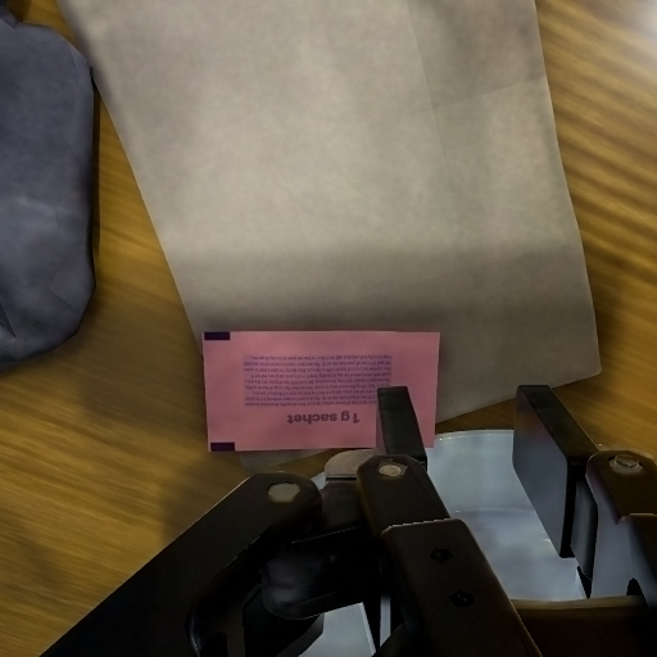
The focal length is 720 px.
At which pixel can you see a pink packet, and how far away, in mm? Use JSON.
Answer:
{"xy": [317, 398], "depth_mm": 193}

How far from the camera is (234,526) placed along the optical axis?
10.7 centimetres

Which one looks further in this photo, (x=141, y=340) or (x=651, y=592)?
(x=141, y=340)

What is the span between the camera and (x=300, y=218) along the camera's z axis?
18.0 cm

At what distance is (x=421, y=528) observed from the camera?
99 mm

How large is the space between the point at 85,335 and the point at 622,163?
14.4 cm

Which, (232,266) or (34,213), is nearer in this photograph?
(34,213)

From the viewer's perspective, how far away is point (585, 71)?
171 mm

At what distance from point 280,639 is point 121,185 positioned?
11.4 centimetres

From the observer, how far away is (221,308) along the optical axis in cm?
18.7

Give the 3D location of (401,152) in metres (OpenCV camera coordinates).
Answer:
(0.017, -0.042, 0.173)

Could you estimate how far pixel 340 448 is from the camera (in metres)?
0.20

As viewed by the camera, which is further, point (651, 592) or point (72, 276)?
point (72, 276)

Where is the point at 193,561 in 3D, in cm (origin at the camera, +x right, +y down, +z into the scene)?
(-1.9, 3.2, 9.9)

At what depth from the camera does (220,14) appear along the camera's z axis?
0.16 meters

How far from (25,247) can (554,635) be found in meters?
0.13

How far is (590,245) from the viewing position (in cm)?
18.5

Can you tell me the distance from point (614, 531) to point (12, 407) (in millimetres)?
157
